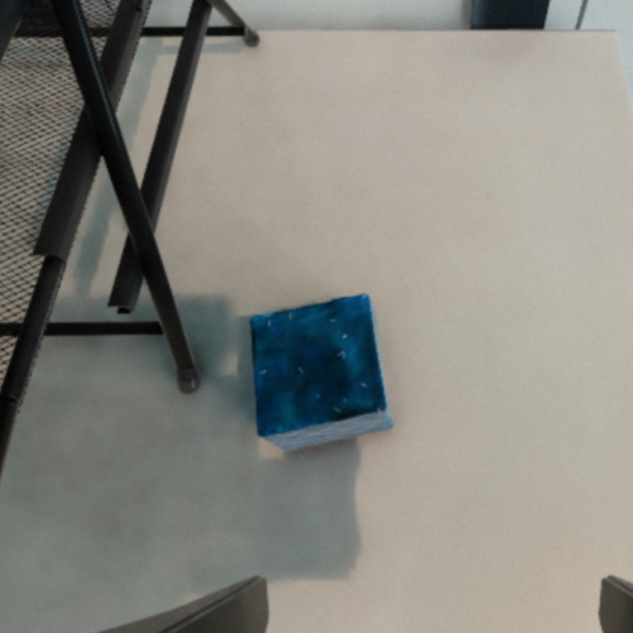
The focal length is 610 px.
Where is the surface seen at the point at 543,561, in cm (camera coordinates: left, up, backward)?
(-11.5, -11.2, -32.3)

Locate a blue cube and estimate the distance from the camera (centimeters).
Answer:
(303, 395), 30.5 centimeters

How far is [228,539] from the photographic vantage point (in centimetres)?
35.5

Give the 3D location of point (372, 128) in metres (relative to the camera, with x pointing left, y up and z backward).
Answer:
(-0.041, 0.135, -0.410)

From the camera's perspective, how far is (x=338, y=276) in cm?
38.3

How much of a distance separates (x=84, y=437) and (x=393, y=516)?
0.17 m

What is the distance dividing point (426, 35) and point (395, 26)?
0.147 ft

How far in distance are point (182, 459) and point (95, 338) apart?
90 mm

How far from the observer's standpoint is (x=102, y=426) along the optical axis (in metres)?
0.38

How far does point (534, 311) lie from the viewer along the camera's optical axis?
1.165ft

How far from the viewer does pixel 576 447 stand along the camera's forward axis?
0.33m

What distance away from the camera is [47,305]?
24.8 cm

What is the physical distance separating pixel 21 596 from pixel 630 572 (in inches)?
11.41

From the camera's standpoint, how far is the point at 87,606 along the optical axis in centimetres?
36.0

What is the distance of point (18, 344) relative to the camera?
0.798 feet
